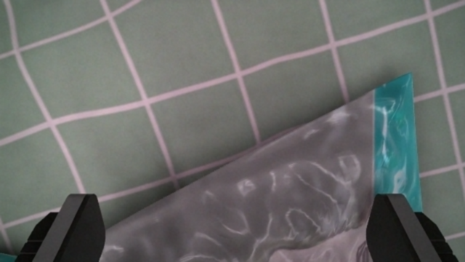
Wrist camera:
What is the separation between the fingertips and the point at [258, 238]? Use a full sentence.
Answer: The gap between the jaw tips and the point at [258, 238] is about 4.8 centimeters.
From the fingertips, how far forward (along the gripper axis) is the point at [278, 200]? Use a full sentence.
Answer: Along the gripper's pointing direction, the point at [278, 200] lies ahead of the fingertips by 3.1 centimeters.
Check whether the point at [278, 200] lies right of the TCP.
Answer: Yes.
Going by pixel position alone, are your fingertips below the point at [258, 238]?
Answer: No.
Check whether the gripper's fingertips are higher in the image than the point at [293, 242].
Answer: Yes.
